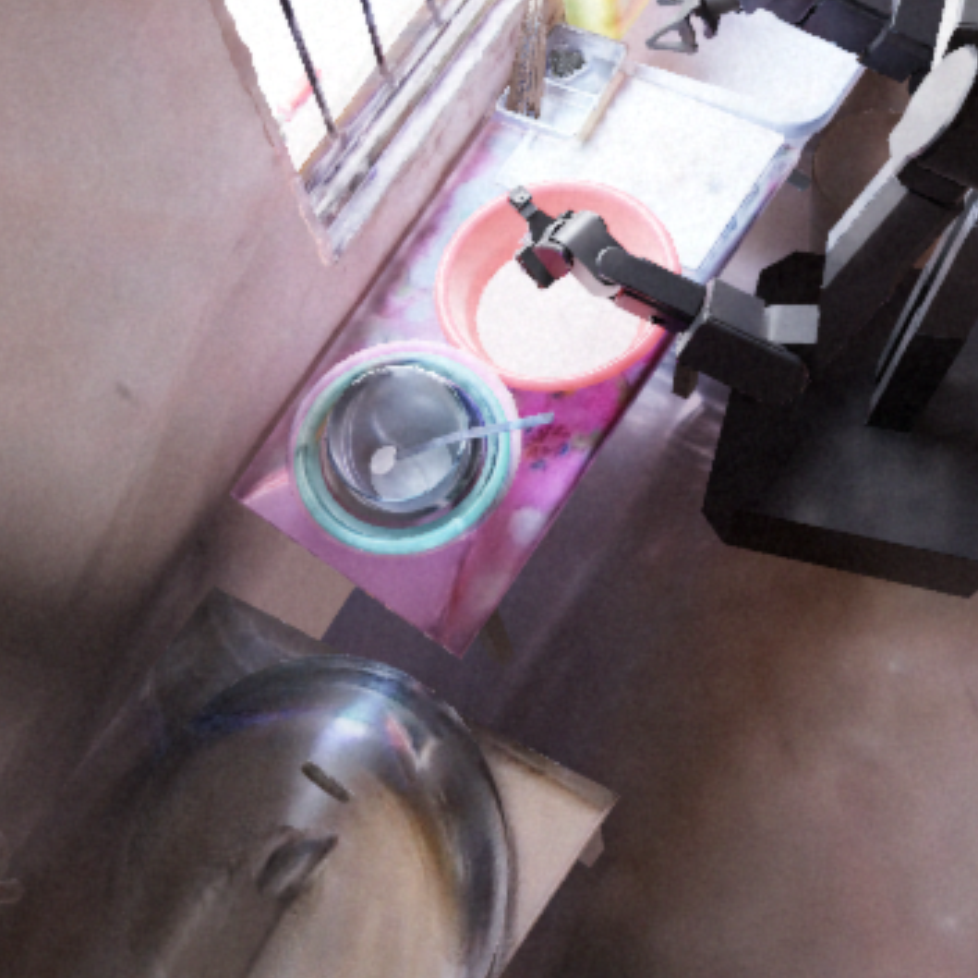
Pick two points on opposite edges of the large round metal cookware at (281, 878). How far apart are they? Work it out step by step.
True span ≈ 56.4 cm
Opposite edges: (124, 878), (509, 878)
Span in pixels = 509 - 124 = 385 px
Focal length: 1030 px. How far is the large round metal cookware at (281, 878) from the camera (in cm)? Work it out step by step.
Depth = focal length × true span / span in pixels = 1030 × 56.4 / 385 = 150.9 cm
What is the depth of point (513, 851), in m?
1.444
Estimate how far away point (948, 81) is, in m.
1.083
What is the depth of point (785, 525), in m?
2.014
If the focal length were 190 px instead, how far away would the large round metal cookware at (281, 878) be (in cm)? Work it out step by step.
Depth = focal length × true span / span in pixels = 190 × 56.4 / 385 = 27.8 cm
